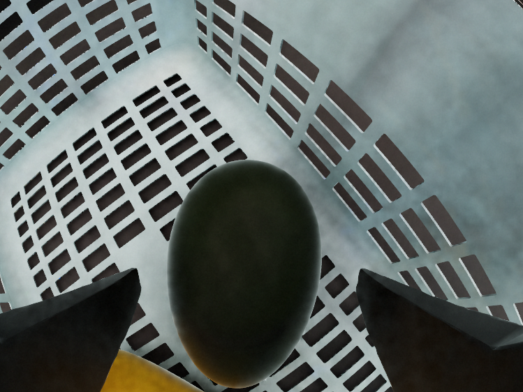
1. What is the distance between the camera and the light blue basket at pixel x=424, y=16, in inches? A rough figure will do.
2 inches.
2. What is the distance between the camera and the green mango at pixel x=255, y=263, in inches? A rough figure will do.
3 inches.
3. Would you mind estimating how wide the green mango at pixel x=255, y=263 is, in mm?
My estimate is 56 millimetres.
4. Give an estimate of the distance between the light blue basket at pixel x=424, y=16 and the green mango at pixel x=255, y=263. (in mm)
It's about 89 millimetres.
